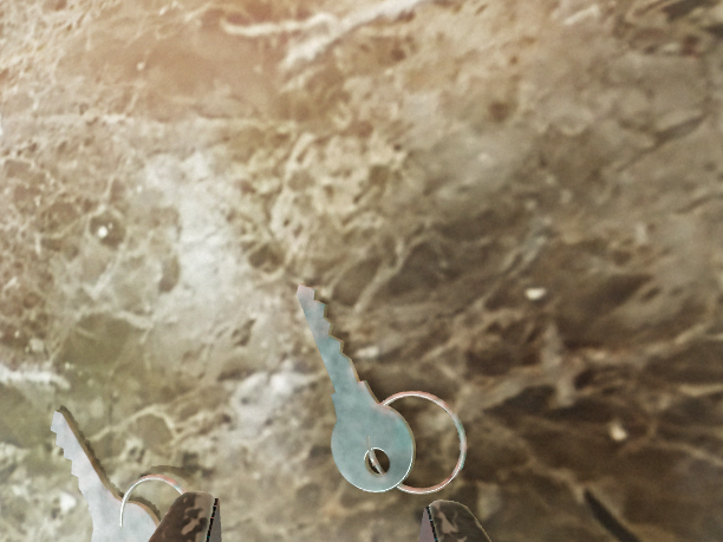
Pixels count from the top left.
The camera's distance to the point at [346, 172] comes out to 14.4 cm.
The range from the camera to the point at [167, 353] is 15.5 cm.
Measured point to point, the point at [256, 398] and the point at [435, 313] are 4.1 cm apart.
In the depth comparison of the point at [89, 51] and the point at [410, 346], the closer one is the point at [410, 346].
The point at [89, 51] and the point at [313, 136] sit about 6.5 cm from each other.
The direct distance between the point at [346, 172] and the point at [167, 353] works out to 5.5 cm.
